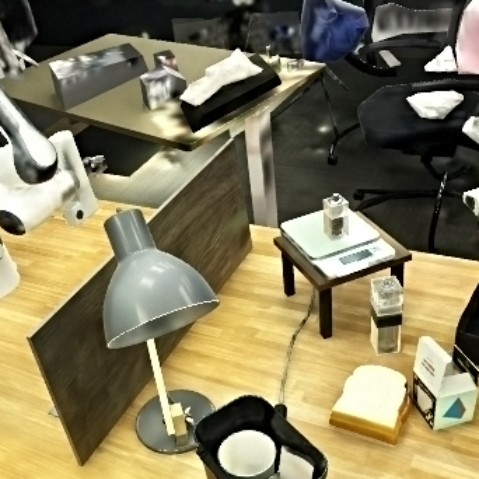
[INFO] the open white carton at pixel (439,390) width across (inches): 4.1
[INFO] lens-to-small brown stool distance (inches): 51.9
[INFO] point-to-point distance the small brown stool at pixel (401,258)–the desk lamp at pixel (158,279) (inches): 26.4
